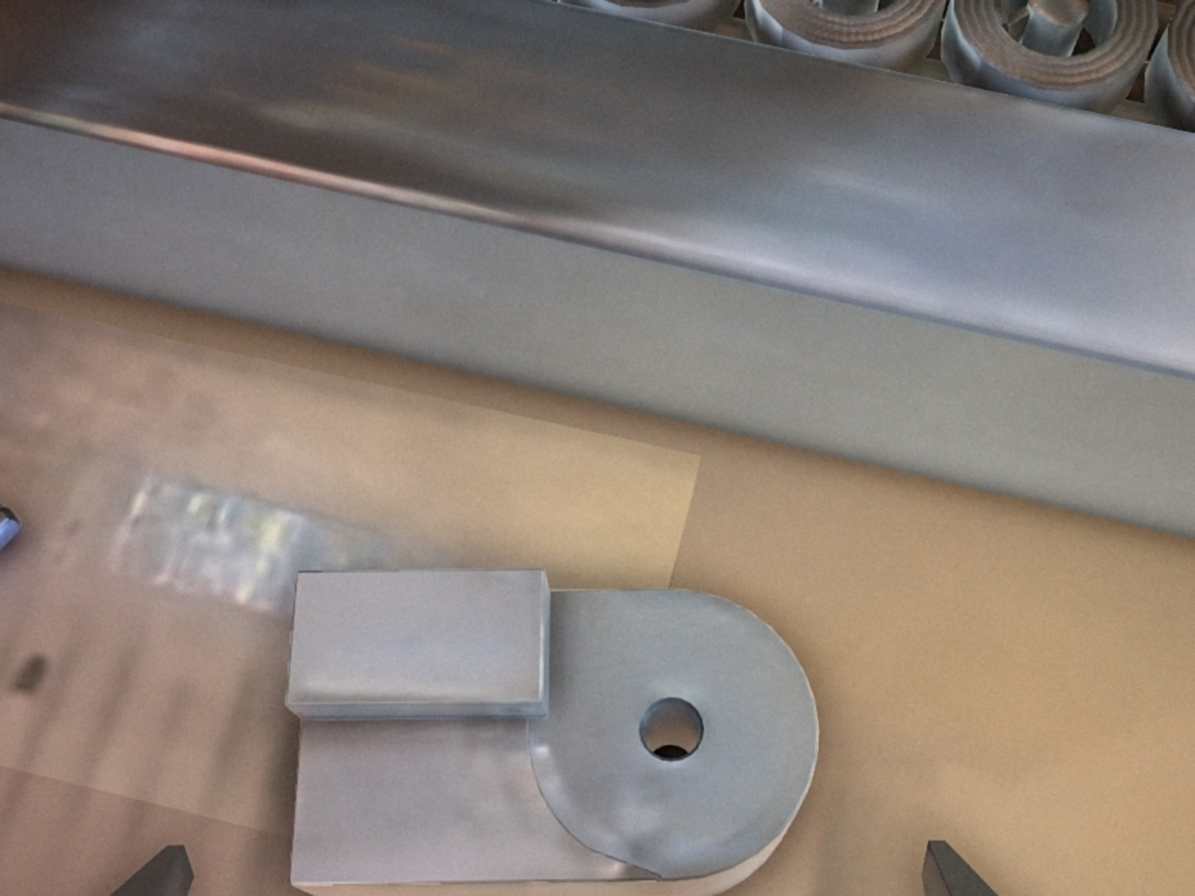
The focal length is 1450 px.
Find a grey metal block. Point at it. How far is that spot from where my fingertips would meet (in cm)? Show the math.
Where the fingertips would meet: pixel (558, 858), depth ≈ 12.5 cm
Grey metal block: pixel (491, 778), depth ≈ 12.6 cm
Forward = object depth - fingertip depth = 12.6 - 12.5 = 0.1 cm
Right of the fingertips ≈ -0.6 cm
Down from the fingertips ≈ -0.7 cm
Straight-line distance = sqrt(forward^2 + right^2 + down^2) = sqrt(0.1^2 + (-0.6)^2 + (-0.7)^2) = 0.9 cm
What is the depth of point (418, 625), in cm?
12.5
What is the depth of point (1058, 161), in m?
0.132
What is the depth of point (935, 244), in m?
0.129
